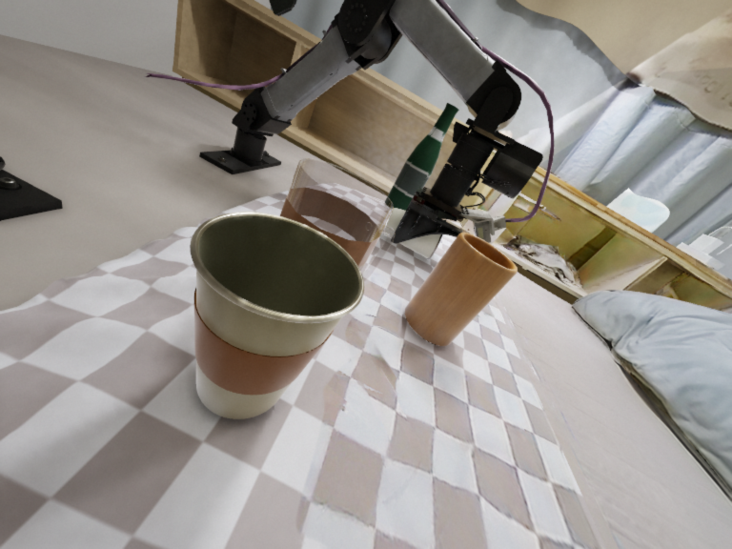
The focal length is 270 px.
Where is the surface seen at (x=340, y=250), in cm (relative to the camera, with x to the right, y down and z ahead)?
(-1.6, -1.5, 16.4)

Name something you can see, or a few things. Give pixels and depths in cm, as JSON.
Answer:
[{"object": "beige cup", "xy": [296, 303], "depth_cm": 18.8}, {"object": "green bottle", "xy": [409, 180], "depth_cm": 66.0}, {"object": "tan bamboo cup", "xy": [437, 300], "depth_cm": 29.6}, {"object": "rags", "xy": [536, 253], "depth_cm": 104.7}]

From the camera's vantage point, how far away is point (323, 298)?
17.4 cm

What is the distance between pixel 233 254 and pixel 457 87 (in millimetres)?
424

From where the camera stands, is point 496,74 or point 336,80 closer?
point 496,74

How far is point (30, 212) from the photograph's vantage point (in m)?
0.265

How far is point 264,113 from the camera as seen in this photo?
53.6 cm

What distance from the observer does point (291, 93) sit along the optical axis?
0.511 meters

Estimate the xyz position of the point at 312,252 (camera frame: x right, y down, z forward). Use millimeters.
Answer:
(-35, -14, 172)

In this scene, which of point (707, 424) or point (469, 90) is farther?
point (707, 424)

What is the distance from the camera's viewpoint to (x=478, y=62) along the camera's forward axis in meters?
0.379

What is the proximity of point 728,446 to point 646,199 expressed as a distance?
0.805 m

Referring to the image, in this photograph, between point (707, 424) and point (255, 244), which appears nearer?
point (255, 244)

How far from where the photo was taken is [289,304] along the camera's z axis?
190mm

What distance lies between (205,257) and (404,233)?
384mm

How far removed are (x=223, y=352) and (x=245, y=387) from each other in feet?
0.092

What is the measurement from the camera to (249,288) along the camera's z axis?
17.7 centimetres

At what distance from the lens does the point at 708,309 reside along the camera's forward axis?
0.810 meters
